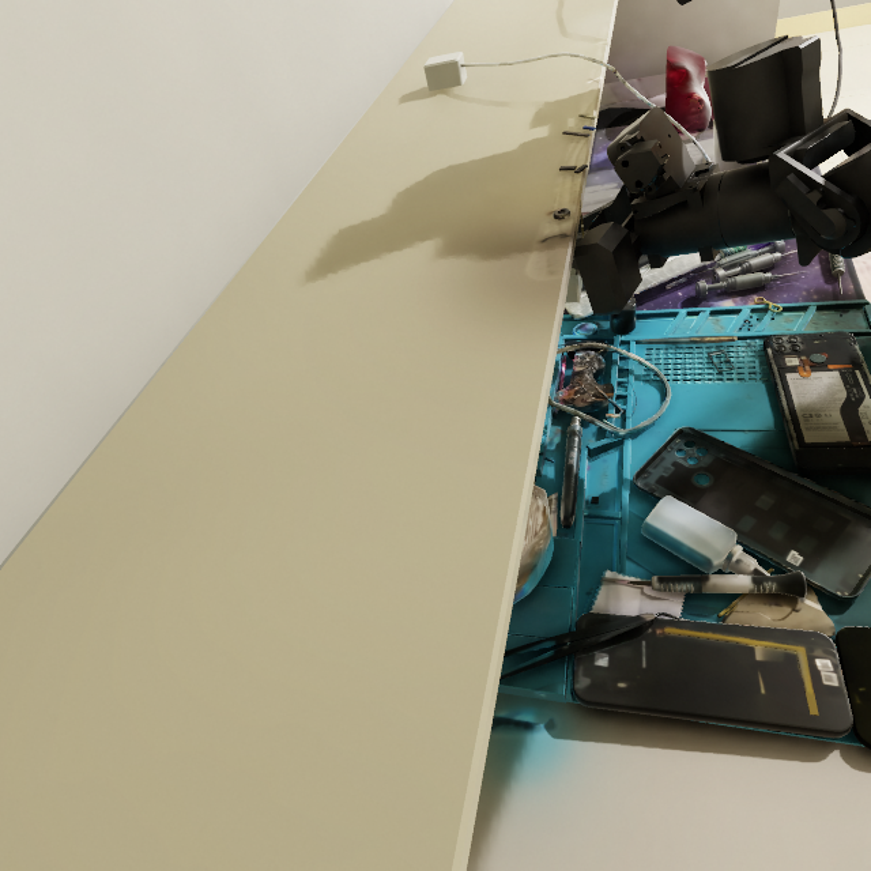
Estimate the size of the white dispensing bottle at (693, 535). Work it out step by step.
Actual size ~ 5.9 cm
Endpoints: (652, 511), (726, 555)
Size in the image = sqrt((726 - 652)**2 + (555 - 511)**2) = 86 px
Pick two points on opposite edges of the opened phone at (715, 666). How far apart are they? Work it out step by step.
Actual size ~ 6.4 cm
Endpoints: (709, 722), (721, 623)
Size in the image = sqrt((721 - 709)**2 + (722 - 623)**2) = 100 px
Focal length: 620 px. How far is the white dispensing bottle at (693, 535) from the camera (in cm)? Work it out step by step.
Distance = focal length * actual size / size in the image = 620 * 5.9 / 86 = 42.5 cm
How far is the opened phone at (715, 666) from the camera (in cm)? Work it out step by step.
Distance = focal length * actual size / size in the image = 620 * 6.4 / 100 = 39.7 cm
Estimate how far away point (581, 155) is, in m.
0.525
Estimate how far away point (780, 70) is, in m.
0.389
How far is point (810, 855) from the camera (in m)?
0.328
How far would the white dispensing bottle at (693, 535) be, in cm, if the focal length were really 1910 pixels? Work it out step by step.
Distance = focal length * actual size / size in the image = 1910 * 5.9 / 86 = 131.0 cm
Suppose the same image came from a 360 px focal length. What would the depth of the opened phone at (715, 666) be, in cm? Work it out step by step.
Distance = focal length * actual size / size in the image = 360 * 6.4 / 100 = 23.0 cm
